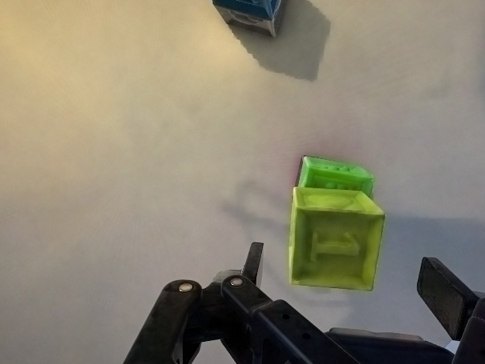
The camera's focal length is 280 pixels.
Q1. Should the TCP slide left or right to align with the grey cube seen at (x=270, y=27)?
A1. Left.

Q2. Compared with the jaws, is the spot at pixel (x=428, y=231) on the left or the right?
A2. Right.

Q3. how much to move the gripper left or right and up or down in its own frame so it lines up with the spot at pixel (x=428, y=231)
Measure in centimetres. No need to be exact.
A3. 14 cm right, 5 cm down.

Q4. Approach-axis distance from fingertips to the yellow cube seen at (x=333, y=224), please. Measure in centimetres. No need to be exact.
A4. 1 cm.

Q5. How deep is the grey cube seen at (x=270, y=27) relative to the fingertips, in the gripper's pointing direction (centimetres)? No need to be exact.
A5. 13 cm.

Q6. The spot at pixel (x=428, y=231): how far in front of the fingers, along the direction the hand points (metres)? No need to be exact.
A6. 0.17 m.

